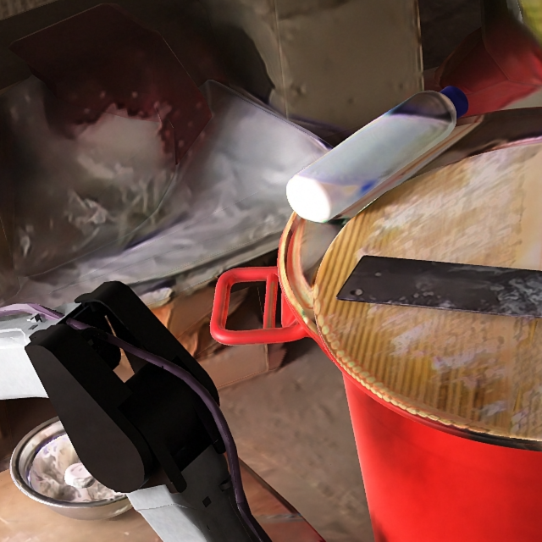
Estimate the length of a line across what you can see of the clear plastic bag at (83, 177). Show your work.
Actual span: about 19.8 cm
Edges: (42, 81), (111, 241)
Apparent span = sqrt((111 - 42)^2 + (241 - 81)^2) = 174 px
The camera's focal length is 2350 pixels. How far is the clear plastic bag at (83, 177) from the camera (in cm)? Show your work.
Depth = focal length * actual span / apparent span = 2350 * 19.8 / 174 = 267.4 cm
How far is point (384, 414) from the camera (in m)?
1.978
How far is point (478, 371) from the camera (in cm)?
184.3
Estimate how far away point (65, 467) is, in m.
2.194
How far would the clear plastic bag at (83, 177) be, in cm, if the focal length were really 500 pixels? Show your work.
Depth = focal length * actual span / apparent span = 500 * 19.8 / 174 = 56.9 cm
